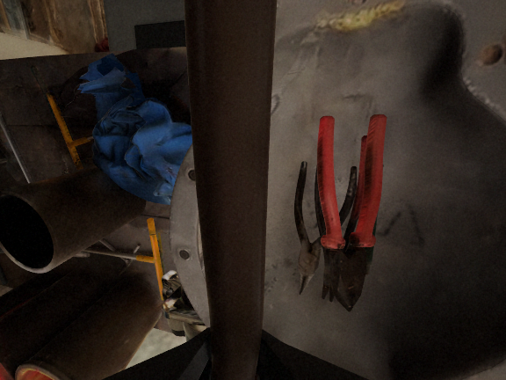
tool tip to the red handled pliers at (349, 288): 0.156 m
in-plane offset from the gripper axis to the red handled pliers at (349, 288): Right by 0.114 m, down by 0.017 m
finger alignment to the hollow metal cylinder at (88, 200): Left by 0.166 m, up by 0.067 m
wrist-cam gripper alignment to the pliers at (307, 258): Right by 0.076 m, up by 0.010 m
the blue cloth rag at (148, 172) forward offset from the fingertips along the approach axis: 0.142 m
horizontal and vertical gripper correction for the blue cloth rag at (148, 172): Left by 0.098 m, up by 0.099 m
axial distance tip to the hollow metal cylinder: 0.142 m
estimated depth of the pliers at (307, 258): 0.235 m
